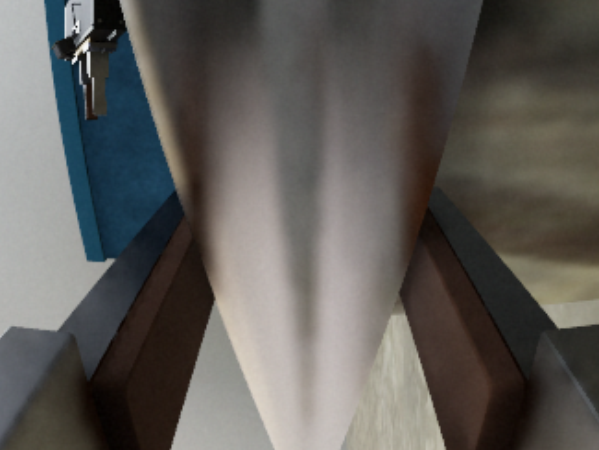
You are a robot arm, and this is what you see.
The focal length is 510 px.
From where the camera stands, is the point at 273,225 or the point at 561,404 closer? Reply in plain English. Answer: The point at 561,404.
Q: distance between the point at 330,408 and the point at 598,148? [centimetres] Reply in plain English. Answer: Close to 10.0 centimetres.
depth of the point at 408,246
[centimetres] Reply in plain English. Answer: It's about 6.6 centimetres away.
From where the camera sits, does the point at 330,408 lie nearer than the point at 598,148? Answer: nope
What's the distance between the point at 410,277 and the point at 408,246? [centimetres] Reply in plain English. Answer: That's roughly 0.7 centimetres.
